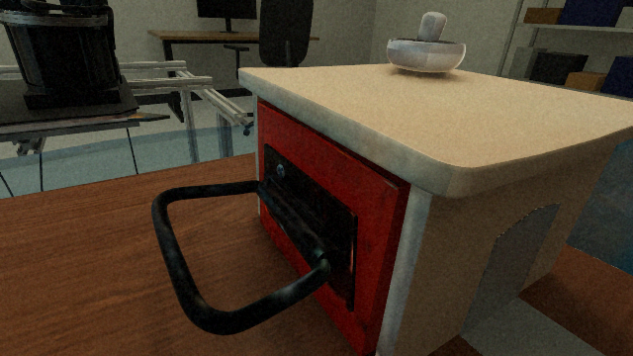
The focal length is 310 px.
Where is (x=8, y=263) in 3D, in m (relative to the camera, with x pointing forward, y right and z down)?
(0.178, -0.175, 0.049)

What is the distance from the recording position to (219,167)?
0.977 feet

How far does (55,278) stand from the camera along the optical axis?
0.557ft

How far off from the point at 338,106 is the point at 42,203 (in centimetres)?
24.6

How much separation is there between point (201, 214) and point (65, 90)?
0.810 ft

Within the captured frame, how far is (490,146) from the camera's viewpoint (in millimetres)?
88

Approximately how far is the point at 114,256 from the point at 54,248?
0.127 feet

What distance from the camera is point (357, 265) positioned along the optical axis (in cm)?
12.5

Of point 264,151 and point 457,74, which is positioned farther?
point 457,74

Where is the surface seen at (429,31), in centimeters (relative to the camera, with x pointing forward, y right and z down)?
(18.6, 6.7, -8.7)

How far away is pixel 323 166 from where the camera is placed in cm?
13.2

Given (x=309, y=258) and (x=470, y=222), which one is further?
(x=309, y=258)

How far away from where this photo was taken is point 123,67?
673 millimetres

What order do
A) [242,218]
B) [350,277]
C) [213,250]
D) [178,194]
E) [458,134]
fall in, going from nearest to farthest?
[458,134] → [350,277] → [178,194] → [213,250] → [242,218]

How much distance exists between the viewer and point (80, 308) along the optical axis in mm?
154

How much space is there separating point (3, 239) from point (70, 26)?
0.233 meters

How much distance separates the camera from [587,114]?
129 mm
